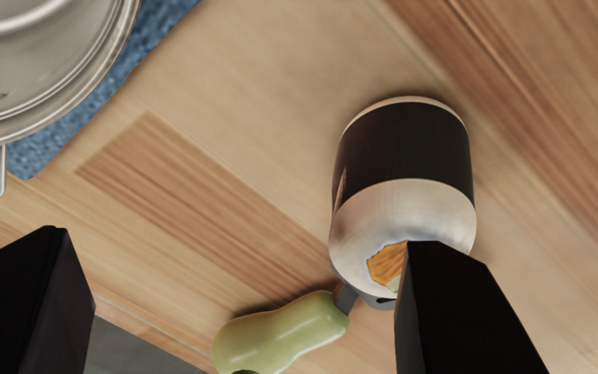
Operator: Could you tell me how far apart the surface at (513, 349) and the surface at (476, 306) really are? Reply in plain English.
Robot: I get 0.8 centimetres.
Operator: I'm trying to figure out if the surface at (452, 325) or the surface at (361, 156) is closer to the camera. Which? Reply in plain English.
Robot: The surface at (452, 325) is nearer the lens.
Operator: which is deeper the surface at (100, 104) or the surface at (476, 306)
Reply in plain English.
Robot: The surface at (100, 104) is more distant.
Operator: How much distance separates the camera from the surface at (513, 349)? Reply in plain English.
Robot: Roughly 8.5 centimetres from the viewpoint.
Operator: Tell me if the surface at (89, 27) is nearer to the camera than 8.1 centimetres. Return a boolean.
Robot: False
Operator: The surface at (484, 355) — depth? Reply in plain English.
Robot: Somewhere near 8.4 centimetres.
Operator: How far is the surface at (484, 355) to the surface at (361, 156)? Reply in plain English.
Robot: It comes to 7.0 centimetres.
